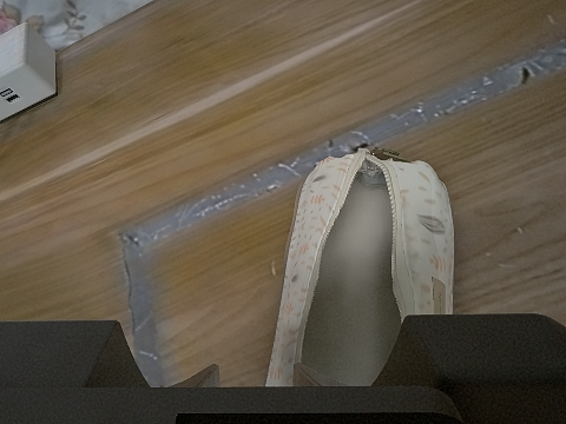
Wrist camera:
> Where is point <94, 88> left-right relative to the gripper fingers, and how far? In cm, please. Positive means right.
-15.8
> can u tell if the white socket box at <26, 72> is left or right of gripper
left
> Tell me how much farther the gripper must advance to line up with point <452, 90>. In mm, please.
170
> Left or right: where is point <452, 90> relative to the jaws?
right
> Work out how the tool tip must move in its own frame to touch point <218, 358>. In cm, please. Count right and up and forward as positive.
(-2.0, -6.6, 6.4)
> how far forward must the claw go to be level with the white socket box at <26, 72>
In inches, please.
11.2
